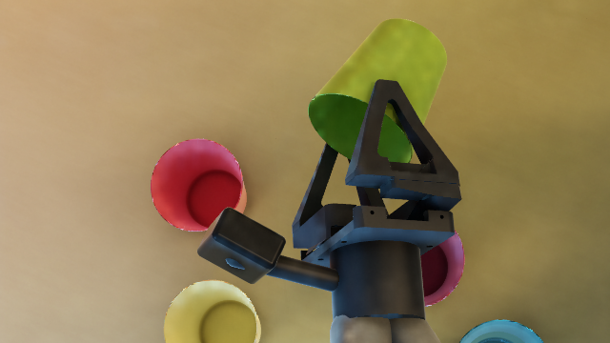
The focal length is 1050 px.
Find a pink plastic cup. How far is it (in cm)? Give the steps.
Location: (212, 175)
Opposite edges: (154, 204), (239, 164)
Size in pixels = √((239 - 154)² + (204 - 164)²) = 94 px
Actual size ≈ 7.6 cm
Distance = focal length × actual size / size in pixels = 1050 × 7.6 / 94 = 84.9 cm
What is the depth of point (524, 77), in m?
0.912
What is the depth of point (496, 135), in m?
0.906
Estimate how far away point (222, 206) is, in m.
0.920
